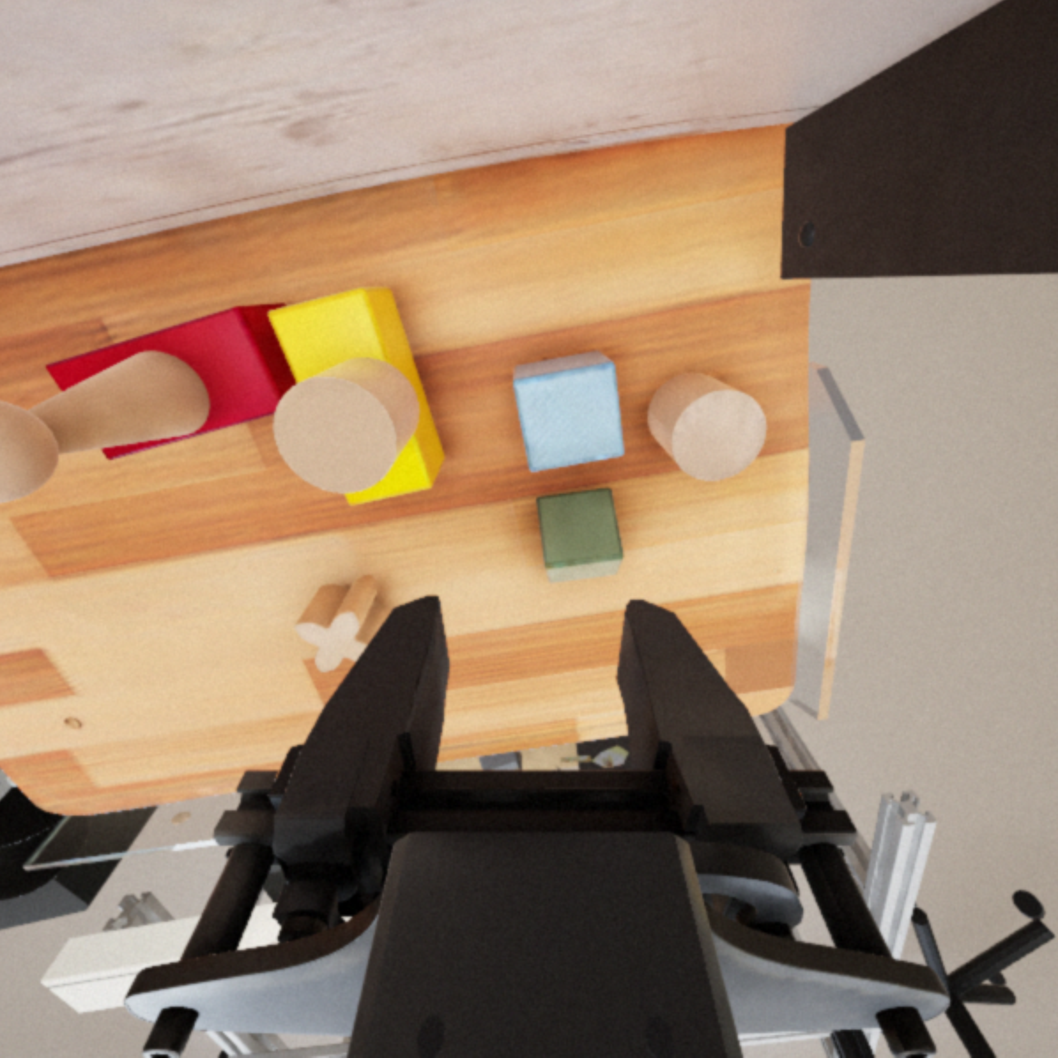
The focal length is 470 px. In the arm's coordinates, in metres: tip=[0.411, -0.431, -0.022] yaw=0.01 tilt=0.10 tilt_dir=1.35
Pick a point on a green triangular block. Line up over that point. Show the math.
Green triangular block: pixel (584, 522)
Where the gripper would land: (528, 503)
Error right in the picture: about 0.021 m
Error up in the picture: about -0.003 m
Picture right, in the arm's axes = (cos(yaw), sin(yaw)) = (cos(0.01), sin(0.01)) = (1.000, 0.010)
Picture up, in the arm's axes = (-sin(yaw), cos(yaw)) = (-0.010, 1.000)
Move = error right * picture right + error up * picture up = 0.021 * (1.000, 0.010) + (-0.003) * (-0.010, 1.000) = (0.021, -0.003) m
Goal = tip + move = (0.411, -0.431) + (0.021, -0.003) = (0.432, -0.434) m
Distance to move = sqrt(0.021^2 + (-0.003)^2) = 0.021 m
Lined up to begin with (within 0.02 m)? 0.021 >= 0.02, so no
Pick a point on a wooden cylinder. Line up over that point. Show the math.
Wooden cylinder: pixel (367, 434)
Where the gripper would land: (528, 503)
Error right in the picture: about -0.040 m
Error up in the picture: about 0.046 m
Picture right, in the arm's axes = (cos(yaw), sin(yaw)) = (cos(0.01), sin(0.01)) = (1.000, 0.010)
Picture up, in the arm's axes = (-sin(yaw), cos(yaw)) = (-0.010, 1.000)
Move = error right * picture right + error up * picture up = -0.040 * (1.000, 0.010) + 0.046 * (-0.010, 1.000) = (-0.040, 0.046) m
Goal = tip + move = (0.411, -0.431) + (-0.040, 0.046) = (0.371, -0.385) m
Distance to move = sqrt((-0.040)^2 + 0.046^2) = 0.061 m
Lined up to begin with (within 0.02 m)? 0.061 >= 0.02, so no
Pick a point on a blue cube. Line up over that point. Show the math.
Blue cube: pixel (556, 416)
Where the gripper would land: (528, 503)
Error right in the picture: about 0.007 m
Error up in the picture: about 0.043 m
Picture right, in the arm's axes = (cos(yaw), sin(yaw)) = (cos(0.01), sin(0.01)) = (1.000, 0.010)
Picture up, in the arm's axes = (-sin(yaw), cos(yaw)) = (-0.010, 1.000)
Move = error right * picture right + error up * picture up = 0.007 * (1.000, 0.010) + 0.043 * (-0.010, 1.000) = (0.007, 0.043) m
Goal = tip + move = (0.411, -0.431) + (0.007, 0.043) = (0.418, -0.388) m
Distance to move = sqrt(0.007^2 + 0.043^2) = 0.044 m
Lined up to begin with (within 0.02 m)? 0.044 >= 0.02, so no
